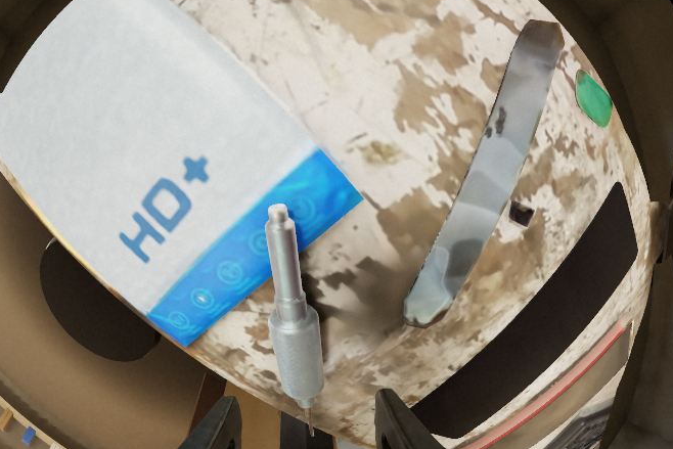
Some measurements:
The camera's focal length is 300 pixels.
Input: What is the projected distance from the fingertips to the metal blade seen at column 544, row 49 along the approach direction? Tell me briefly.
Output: That'd be 2.1cm.
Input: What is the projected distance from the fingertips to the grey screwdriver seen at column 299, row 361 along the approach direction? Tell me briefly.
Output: That'd be 0.7cm.
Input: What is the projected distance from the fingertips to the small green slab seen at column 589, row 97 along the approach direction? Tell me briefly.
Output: That'd be 2.2cm.
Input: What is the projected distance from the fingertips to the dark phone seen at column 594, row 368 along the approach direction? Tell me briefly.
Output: That'd be 1.5cm.
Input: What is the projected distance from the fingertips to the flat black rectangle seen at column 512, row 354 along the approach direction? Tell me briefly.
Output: That'd be 2.3cm.
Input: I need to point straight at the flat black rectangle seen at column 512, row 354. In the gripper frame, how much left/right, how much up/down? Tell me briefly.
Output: You'd move 10.6cm right and 1.3cm down.
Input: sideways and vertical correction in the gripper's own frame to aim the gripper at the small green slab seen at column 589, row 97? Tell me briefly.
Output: Shift 11.3cm right and 11.2cm up.
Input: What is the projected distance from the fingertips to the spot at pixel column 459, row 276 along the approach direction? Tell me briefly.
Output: That'd be 2.3cm.
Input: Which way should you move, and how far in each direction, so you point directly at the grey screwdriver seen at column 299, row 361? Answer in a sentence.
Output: Move 0.2cm left and 1.5cm up to align with the grey screwdriver seen at column 299, row 361.
